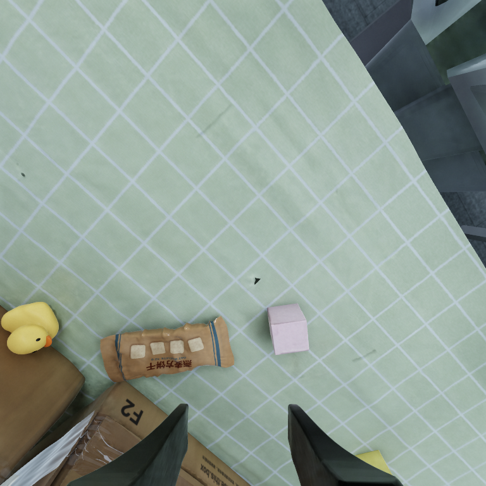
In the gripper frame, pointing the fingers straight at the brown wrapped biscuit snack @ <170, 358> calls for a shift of 77 millimetres to the left and 10 millimetres down.
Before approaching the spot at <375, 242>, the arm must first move 141 millimetres to the right and 116 millimetres up.
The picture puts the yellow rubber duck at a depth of 218 millimetres.
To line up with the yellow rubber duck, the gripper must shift left.
